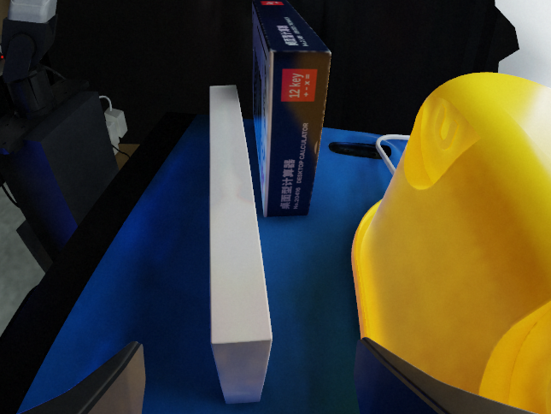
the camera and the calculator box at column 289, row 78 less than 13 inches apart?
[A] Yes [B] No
A
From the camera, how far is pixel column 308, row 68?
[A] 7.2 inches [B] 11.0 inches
A
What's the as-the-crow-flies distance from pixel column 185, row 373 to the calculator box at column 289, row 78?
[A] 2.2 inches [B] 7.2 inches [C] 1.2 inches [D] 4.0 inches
B
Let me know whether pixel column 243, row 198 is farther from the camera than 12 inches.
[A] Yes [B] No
B
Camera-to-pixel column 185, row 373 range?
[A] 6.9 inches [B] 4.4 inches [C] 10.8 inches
A
